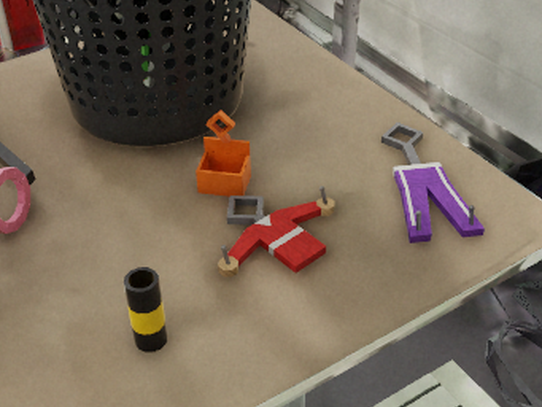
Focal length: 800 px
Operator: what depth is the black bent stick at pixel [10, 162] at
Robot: The camera sees the black bent stick at pixel [10, 162] at a depth of 78.1cm.
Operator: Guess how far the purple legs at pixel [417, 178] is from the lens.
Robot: The distance from the camera to the purple legs at pixel [417, 178] comes out to 79.0cm.
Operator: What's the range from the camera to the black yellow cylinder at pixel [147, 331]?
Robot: Relative to the camera, the black yellow cylinder at pixel [147, 331] sits at a depth of 62.5cm.
